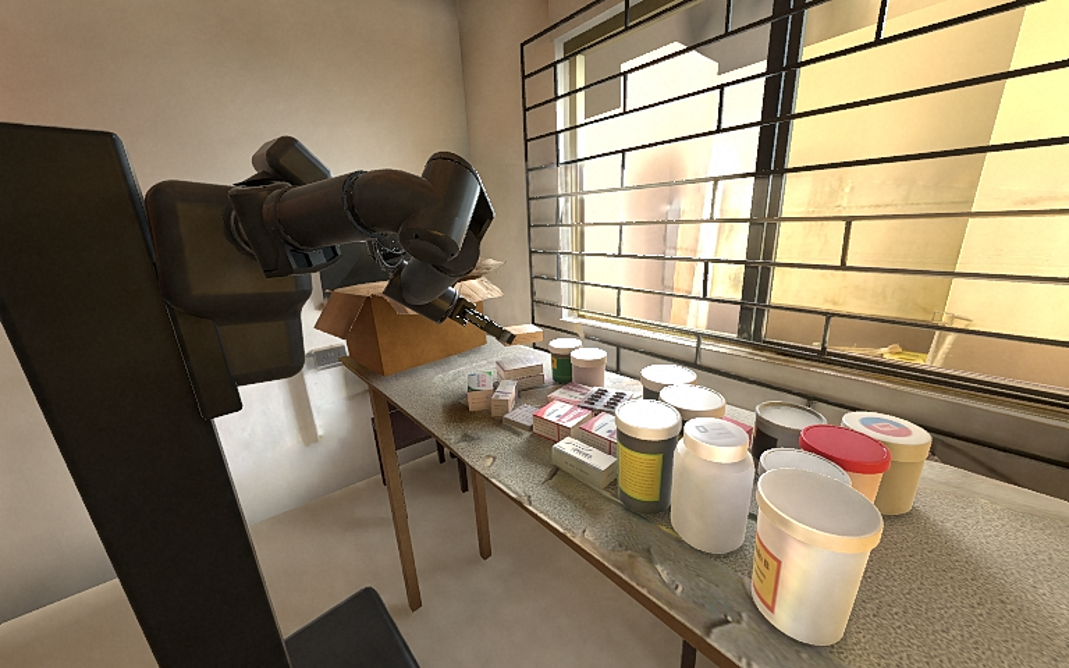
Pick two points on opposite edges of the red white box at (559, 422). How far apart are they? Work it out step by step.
Real size ≈ 9.0 cm
Opposite edges: (533, 414), (578, 428)
Apparent size = √((578 − 533)² + (428 − 414)²) = 47 px
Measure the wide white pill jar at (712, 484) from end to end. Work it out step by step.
Real size ≈ 15.3 cm
Opposite edges: (707, 552), (717, 418)
Apparent size = √((717 − 707)² + (552 − 418)²) = 134 px
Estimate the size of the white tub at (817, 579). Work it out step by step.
Real size ≈ 15.1 cm
Opposite edges: (774, 626), (831, 477)
Apparent size = √((831 − 774)² + (626 − 477)²) = 160 px
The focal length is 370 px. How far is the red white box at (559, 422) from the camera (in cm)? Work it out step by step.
Depth = focal length × real size ÷ apparent size = 370 × 9.0 ÷ 47 = 70.9 cm
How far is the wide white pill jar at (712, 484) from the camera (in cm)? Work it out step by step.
Depth = focal length × real size ÷ apparent size = 370 × 15.3 ÷ 134 = 42.2 cm
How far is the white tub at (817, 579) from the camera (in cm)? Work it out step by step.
Depth = focal length × real size ÷ apparent size = 370 × 15.1 ÷ 160 = 34.9 cm
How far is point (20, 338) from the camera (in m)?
0.53
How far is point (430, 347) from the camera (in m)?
1.09
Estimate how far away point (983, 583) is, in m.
0.39
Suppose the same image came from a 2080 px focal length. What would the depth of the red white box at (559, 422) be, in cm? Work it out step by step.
Depth = focal length × real size ÷ apparent size = 2080 × 9.0 ÷ 47 = 398.3 cm
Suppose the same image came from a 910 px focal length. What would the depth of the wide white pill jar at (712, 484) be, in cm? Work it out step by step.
Depth = focal length × real size ÷ apparent size = 910 × 15.3 ÷ 134 = 103.9 cm
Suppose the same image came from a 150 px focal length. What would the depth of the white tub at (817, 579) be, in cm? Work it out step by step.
Depth = focal length × real size ÷ apparent size = 150 × 15.1 ÷ 160 = 14.2 cm
